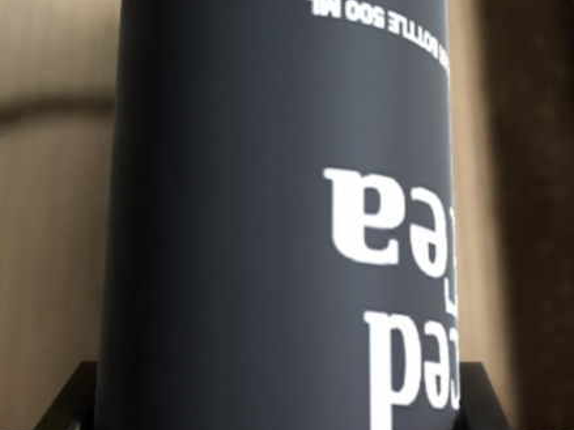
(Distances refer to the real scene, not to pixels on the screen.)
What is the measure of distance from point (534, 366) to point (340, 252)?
8.6 cm

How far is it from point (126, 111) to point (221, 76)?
0.079 feet

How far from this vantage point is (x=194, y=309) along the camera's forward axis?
0.457 feet

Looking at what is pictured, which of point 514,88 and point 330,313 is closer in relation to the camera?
point 330,313

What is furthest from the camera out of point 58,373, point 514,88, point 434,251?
point 514,88

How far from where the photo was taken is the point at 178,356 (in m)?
0.14

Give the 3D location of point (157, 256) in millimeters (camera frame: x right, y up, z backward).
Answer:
(-22, -7, -146)

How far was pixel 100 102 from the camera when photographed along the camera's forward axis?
22.1cm

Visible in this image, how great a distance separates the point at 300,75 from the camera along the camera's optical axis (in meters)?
0.15

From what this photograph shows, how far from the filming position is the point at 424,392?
0.468 feet

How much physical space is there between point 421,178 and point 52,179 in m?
0.10

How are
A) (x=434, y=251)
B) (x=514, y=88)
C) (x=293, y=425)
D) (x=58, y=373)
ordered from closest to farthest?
(x=293, y=425)
(x=434, y=251)
(x=58, y=373)
(x=514, y=88)

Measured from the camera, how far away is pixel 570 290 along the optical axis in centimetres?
20.8

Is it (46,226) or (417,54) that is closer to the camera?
(417,54)

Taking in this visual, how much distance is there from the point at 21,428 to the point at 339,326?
98 mm

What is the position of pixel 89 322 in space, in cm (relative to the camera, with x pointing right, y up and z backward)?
(-4.6, -2.5, -20.6)

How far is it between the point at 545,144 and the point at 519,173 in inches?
0.42

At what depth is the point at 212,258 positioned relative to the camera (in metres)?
0.14

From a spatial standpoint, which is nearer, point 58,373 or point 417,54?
point 417,54

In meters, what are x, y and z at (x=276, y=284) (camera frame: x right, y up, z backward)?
(-0.002, -0.011, -0.137)

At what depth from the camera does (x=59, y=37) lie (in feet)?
0.74

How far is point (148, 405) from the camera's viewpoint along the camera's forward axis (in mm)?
139
